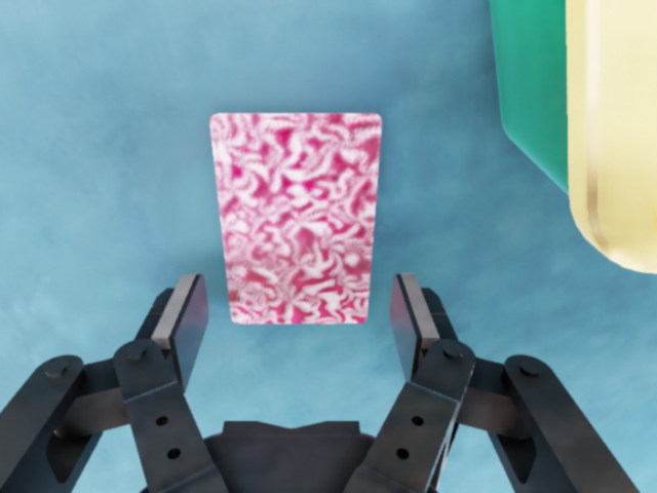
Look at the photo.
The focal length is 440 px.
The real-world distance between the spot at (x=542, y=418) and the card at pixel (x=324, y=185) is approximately 9.3 cm.
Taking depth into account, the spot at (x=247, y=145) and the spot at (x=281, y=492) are 10.3 cm apart.
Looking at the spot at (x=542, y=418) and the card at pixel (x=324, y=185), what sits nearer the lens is the spot at (x=542, y=418).
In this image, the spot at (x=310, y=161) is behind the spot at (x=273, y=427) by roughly 4.9 cm.
